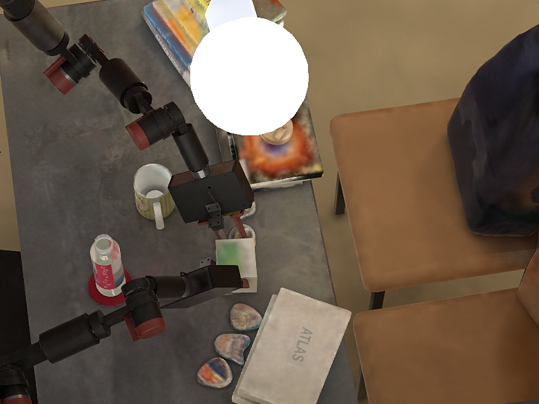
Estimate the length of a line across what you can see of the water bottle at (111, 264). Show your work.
Actual size ≈ 5.5 cm
Opposite edges: (93, 268), (122, 262)
Apparent size = sqrt((122 - 93)^2 + (268 - 262)^2) = 30 px
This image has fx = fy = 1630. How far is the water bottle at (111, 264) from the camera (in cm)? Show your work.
Distance from the camera = focal length * actual size / apparent size = 1630 * 5.5 / 30 = 298.8 cm
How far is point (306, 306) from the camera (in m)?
3.107
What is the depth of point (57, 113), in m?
3.388
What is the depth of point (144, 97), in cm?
306.7
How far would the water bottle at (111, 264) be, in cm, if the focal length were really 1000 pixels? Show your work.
Distance from the camera = focal length * actual size / apparent size = 1000 * 5.5 / 30 = 183.3 cm
